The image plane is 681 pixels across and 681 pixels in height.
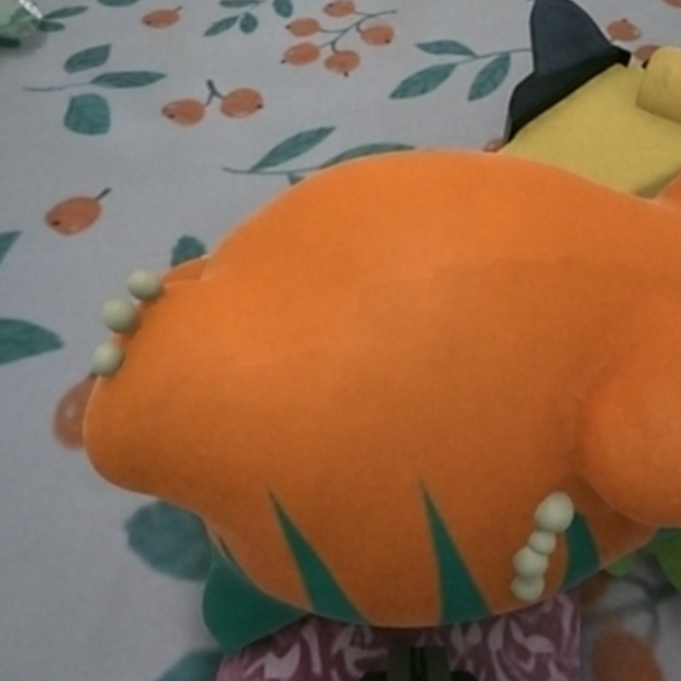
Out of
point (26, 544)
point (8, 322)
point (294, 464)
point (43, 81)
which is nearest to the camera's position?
point (294, 464)

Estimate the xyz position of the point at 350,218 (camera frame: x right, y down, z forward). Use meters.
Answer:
(0.002, -0.021, 0.098)

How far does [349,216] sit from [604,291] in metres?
0.05

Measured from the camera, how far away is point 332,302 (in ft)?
0.30

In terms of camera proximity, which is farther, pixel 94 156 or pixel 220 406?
pixel 94 156

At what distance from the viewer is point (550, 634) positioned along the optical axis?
5.87 inches

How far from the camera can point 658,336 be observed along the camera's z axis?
0.09 m

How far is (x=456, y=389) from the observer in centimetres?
8.6

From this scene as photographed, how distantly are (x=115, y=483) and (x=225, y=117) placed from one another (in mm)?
228

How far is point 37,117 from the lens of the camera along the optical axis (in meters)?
0.29

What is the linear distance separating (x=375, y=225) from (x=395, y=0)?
1.030ft

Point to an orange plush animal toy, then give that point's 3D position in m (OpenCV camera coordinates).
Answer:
(330, 337), at (-0.001, -0.001, 0.090)

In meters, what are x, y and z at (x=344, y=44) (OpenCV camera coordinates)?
(0.002, -0.171, 0.315)

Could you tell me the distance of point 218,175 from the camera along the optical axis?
0.855 ft

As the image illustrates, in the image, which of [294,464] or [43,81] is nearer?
[294,464]

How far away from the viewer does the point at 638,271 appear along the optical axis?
0.10 m

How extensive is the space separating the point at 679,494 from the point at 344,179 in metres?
0.08

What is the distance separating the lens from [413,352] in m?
0.09
